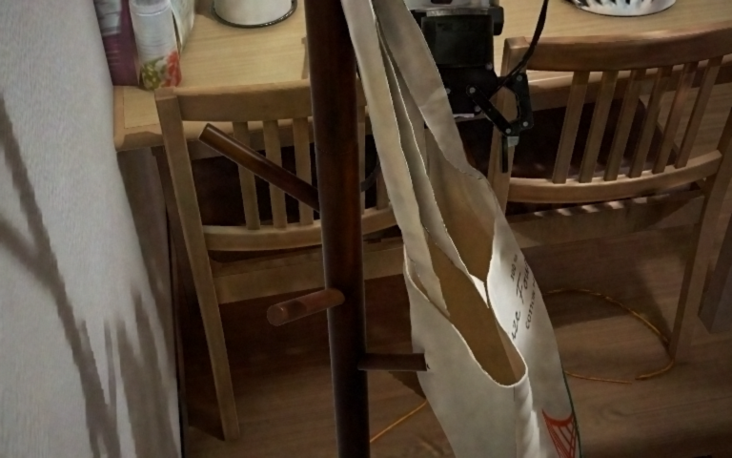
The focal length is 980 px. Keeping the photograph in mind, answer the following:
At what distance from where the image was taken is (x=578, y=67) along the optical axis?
1.563 metres

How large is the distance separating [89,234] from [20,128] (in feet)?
1.033

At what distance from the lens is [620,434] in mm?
2035

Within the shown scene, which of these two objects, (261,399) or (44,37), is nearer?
(44,37)

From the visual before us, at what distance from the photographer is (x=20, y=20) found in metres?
0.938

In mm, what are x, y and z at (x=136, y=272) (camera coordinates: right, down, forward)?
(-376, 71, 1606)

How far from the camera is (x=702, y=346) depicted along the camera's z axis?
220.8cm

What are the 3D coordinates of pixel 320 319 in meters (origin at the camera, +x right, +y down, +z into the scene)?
(-0.106, 0.212, 2.304)

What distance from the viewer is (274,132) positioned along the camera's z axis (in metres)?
1.527

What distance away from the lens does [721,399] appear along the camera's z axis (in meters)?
2.096

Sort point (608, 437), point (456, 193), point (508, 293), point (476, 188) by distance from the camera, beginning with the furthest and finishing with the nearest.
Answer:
point (608, 437) → point (456, 193) → point (476, 188) → point (508, 293)

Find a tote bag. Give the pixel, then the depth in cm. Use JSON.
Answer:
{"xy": [471, 363], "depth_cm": 85.2}

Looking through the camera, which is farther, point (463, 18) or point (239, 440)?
point (239, 440)

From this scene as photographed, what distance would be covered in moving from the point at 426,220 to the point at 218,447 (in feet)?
4.406

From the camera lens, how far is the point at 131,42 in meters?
1.618

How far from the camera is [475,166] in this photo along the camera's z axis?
2.007 m

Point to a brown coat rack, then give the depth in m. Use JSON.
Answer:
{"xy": [340, 236], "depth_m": 0.916}

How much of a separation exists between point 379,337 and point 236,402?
361mm

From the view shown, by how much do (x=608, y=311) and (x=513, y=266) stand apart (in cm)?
138.6
